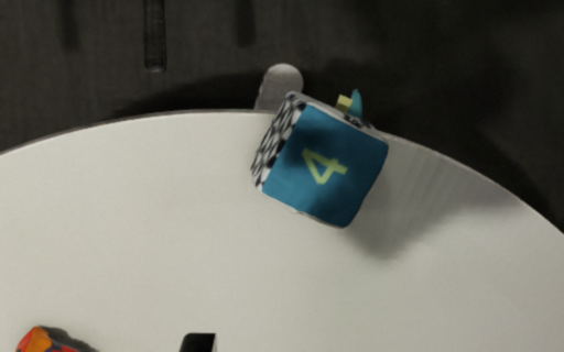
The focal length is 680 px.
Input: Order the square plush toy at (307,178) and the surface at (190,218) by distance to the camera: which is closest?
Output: the square plush toy at (307,178)
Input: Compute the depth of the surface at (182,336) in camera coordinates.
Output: approx. 624 millimetres
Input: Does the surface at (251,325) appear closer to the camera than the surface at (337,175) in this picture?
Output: no
